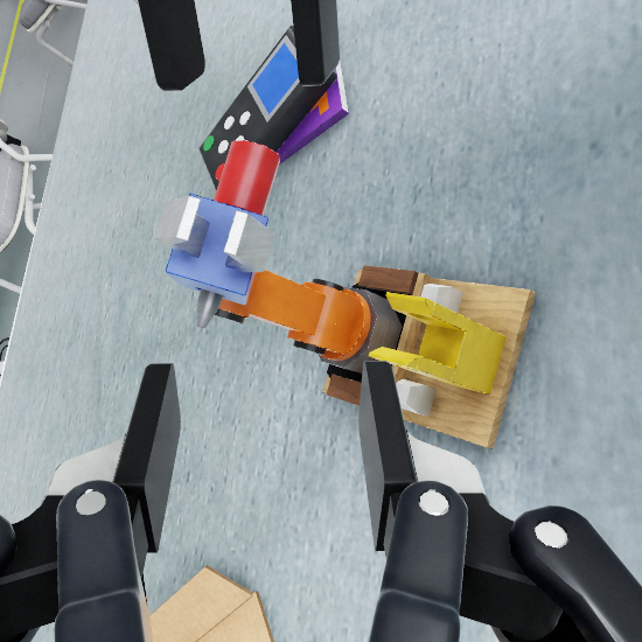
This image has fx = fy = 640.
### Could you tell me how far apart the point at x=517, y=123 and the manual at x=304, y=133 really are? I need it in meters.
About 0.152 meters apart.

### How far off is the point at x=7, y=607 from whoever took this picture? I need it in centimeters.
I'd estimate 10.6 centimeters.

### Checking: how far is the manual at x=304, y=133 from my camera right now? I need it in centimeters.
Close to 42.6 centimeters.

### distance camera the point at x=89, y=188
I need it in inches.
I'd say 26.4 inches.

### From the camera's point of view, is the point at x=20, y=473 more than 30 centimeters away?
yes

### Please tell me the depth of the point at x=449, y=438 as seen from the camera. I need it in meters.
It's 0.304 meters away.

